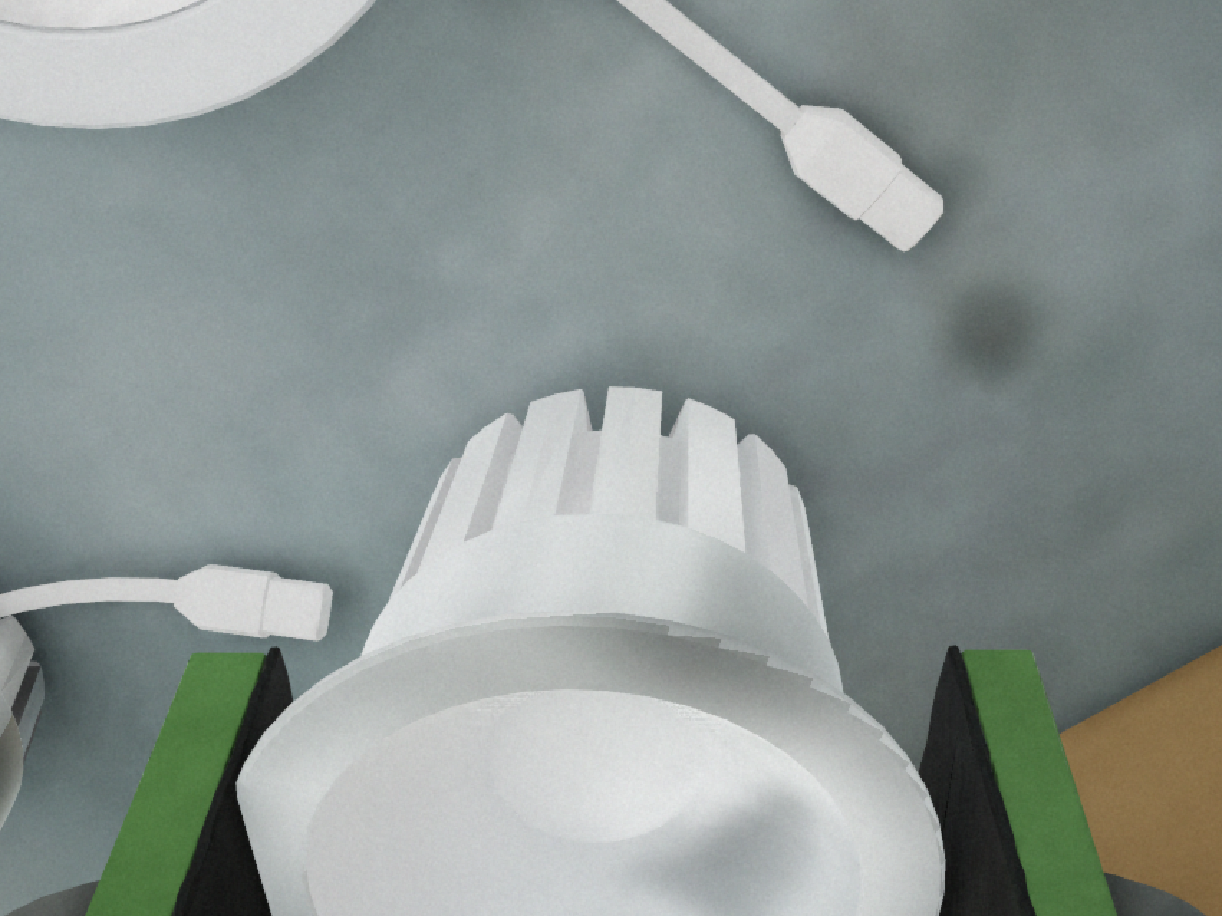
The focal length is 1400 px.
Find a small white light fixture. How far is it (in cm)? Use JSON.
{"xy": [467, 880], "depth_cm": 14.6}
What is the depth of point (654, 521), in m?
0.137
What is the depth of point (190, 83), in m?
0.111
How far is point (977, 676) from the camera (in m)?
0.135
